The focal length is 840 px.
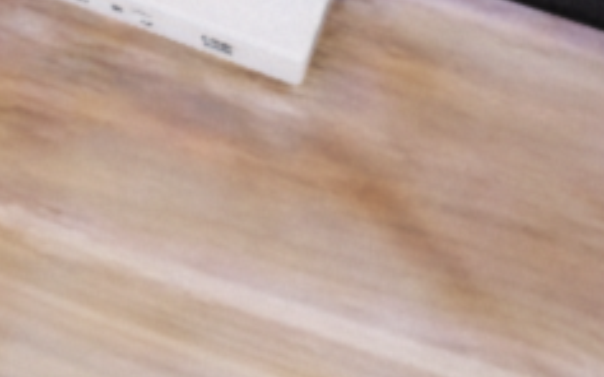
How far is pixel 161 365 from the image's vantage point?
37.5 cm

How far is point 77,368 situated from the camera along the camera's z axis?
14.72 inches

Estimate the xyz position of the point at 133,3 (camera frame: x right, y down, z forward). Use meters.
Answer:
(-0.069, -0.076, 0.347)

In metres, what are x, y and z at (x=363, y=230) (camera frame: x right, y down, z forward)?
(0.028, 0.019, 0.383)

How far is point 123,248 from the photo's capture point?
14.93 inches

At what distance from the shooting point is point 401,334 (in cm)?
37.9

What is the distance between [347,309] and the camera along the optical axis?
0.380m

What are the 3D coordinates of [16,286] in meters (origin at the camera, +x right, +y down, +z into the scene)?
(-0.124, 0.043, 0.376)

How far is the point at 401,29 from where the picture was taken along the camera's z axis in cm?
39.3

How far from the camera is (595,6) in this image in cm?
44.0

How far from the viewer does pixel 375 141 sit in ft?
1.271

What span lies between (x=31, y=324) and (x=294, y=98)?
6.01 inches

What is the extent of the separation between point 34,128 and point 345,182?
0.465 feet

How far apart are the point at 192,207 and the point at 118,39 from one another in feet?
0.278

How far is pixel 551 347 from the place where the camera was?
0.381 m

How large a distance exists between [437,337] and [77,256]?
0.164m
